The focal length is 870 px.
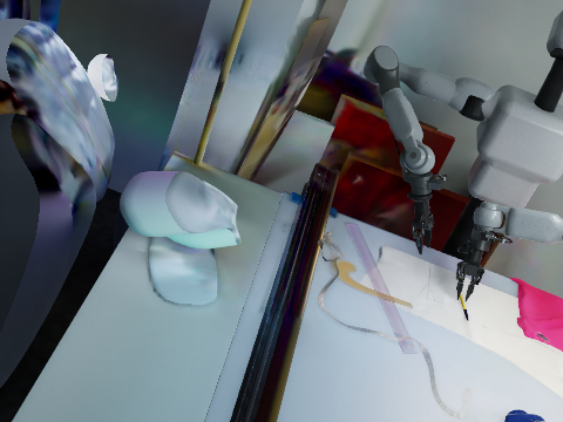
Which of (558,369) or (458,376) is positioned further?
(558,369)

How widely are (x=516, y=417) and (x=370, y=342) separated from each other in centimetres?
46.8

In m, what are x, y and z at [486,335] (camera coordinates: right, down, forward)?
(0.663, 0.405, 2.822)

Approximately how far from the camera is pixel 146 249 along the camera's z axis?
102.90 inches

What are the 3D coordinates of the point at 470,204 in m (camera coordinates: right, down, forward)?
(0.675, -0.023, 3.104)

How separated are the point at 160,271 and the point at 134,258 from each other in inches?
3.53

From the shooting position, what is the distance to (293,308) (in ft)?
8.52

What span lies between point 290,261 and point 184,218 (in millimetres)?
416

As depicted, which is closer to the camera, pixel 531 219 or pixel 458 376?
pixel 458 376

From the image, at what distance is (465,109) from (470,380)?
0.89m

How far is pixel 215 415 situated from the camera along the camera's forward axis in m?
2.19

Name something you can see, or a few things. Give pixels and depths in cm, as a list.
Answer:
- folded white cloth (171, 208): 251.1 cm
- bright pink cloth (560, 325): 299.7 cm
- white pattern paper sheet (485, 305): 295.8 cm
- clear pinkish straight ruler (373, 277): 287.3 cm
- white tape measure (326, 286): 274.4 cm
- long dark rail (258, 395): 228.0 cm

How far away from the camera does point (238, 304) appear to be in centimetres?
255.2

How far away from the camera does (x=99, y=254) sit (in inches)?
149.77

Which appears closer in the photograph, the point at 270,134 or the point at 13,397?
the point at 13,397

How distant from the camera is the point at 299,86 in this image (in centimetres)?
325.3

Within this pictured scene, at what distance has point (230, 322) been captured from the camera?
8.124 ft

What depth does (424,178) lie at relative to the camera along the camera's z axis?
2.74 meters
